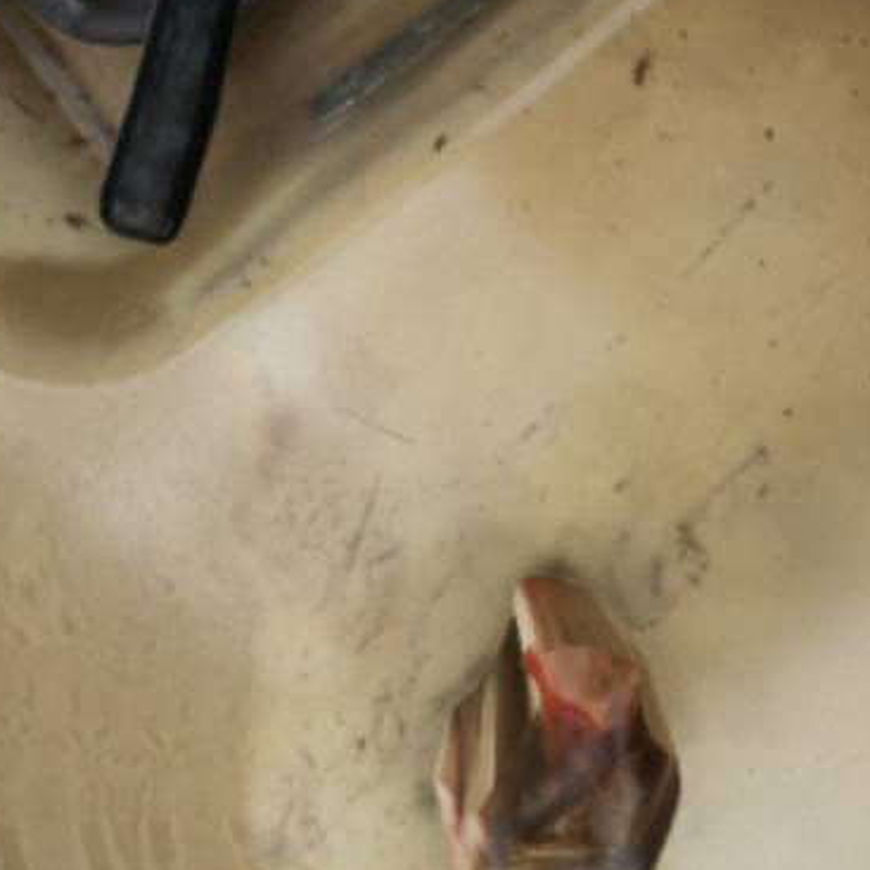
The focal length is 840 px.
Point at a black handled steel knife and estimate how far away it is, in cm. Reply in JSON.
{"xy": [157, 100], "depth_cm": 25.0}
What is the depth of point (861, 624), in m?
0.271
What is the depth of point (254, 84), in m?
0.338
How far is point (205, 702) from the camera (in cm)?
27.1
